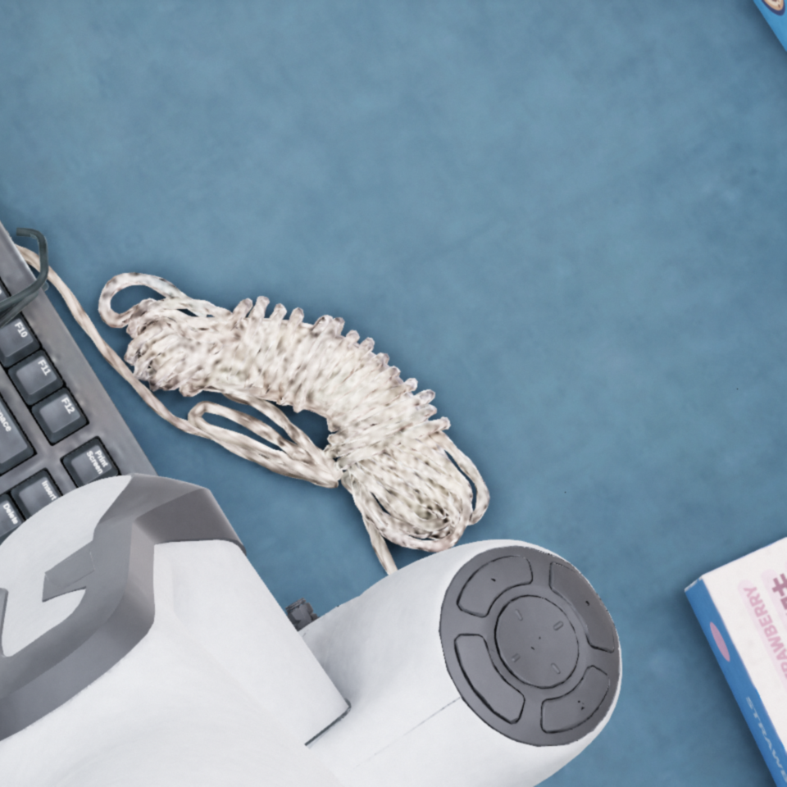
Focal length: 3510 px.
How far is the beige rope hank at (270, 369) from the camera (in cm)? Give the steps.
Physical size ≈ 18.7 cm
Endpoints: (120, 274), (487, 506)
Size in the image = √((487 − 120)² + (506 − 274)²) = 434 px
Depth = focal length × physical size / size in the image = 3510 × 18.7 / 434 = 151.2 cm
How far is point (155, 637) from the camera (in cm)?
99.2
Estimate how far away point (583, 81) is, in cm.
154.5
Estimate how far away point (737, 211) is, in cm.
153.7
